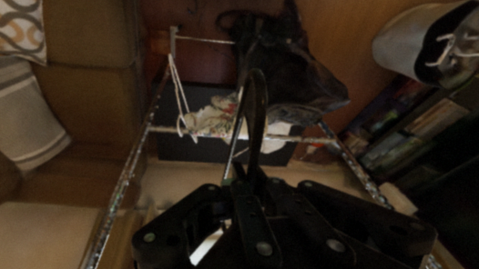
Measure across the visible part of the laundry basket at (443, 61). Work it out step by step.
True size ≈ 49.1 cm
Edge pixels: (433, 3), (445, 89)
Size in pixels = sqrt((445 - 433)^2 + (89 - 3)^2) = 87 px
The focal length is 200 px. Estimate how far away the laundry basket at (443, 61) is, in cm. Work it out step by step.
Depth = focal length * true size / size in pixels = 200 * 49.1 / 87 = 112.9 cm
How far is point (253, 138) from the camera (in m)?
0.123
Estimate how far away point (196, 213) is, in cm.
10.2
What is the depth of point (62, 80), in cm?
97.6
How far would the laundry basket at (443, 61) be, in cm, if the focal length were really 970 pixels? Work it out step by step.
Depth = focal length * true size / size in pixels = 970 * 49.1 / 87 = 547.4 cm
